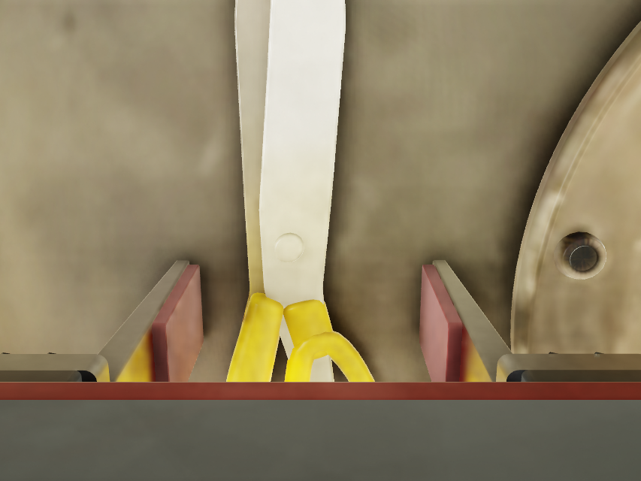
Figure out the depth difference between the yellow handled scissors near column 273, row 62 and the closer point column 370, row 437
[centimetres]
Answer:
7.9
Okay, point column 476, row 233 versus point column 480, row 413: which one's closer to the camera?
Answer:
point column 480, row 413
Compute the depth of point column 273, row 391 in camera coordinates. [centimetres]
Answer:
9.8
